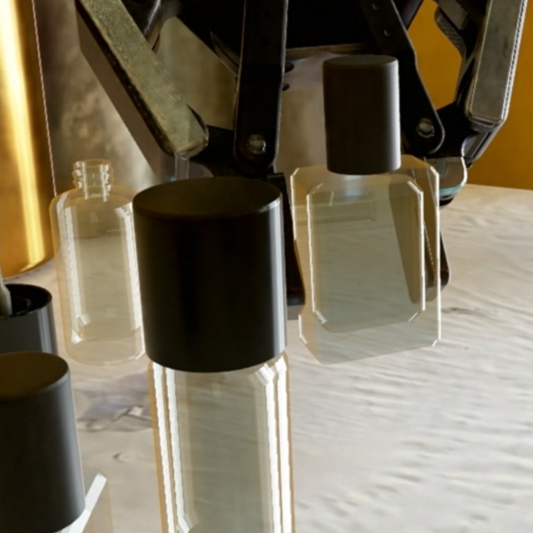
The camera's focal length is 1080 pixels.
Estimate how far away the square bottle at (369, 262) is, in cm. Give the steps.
True size ~ 5.0 cm
Opposite edges: (364, 175), (375, 356)
Apparent size = sqrt((375 - 364)**2 + (356 - 175)**2) = 181 px
Depth = focal length * true size / apparent size = 1080 * 5.0 / 181 = 29.8 cm
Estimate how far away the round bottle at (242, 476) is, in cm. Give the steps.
True size ~ 3.1 cm
Opposite edges: (157, 483), (292, 473)
Apparent size = sqrt((292 - 157)**2 + (483 - 473)**2) = 135 px
Depth = focal length * true size / apparent size = 1080 * 3.1 / 135 = 24.8 cm
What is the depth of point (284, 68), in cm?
31.3
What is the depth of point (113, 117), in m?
0.500
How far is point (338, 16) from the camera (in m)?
0.315
